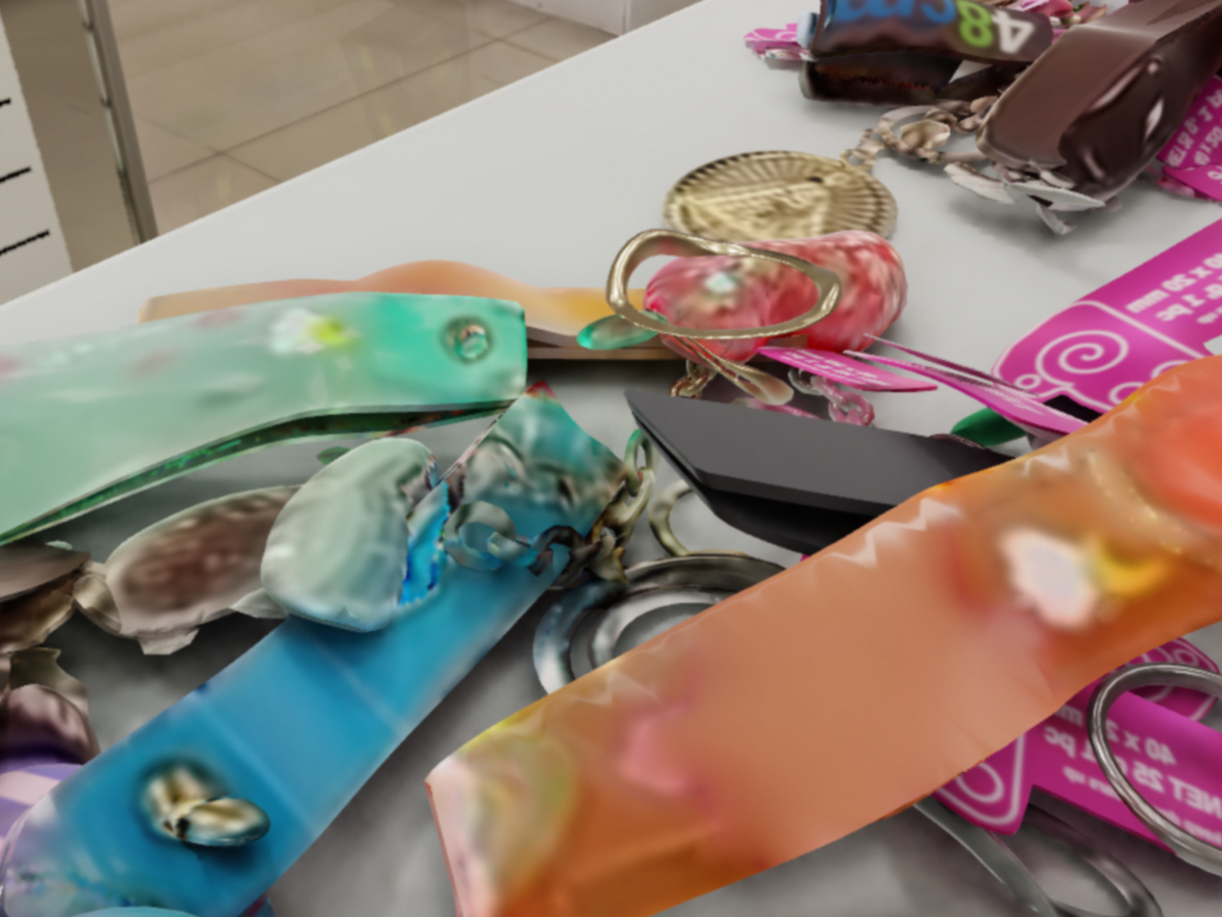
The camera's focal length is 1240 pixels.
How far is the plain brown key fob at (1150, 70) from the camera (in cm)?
26.0
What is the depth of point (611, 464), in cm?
16.5
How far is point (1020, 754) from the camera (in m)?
0.136
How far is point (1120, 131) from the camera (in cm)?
23.9
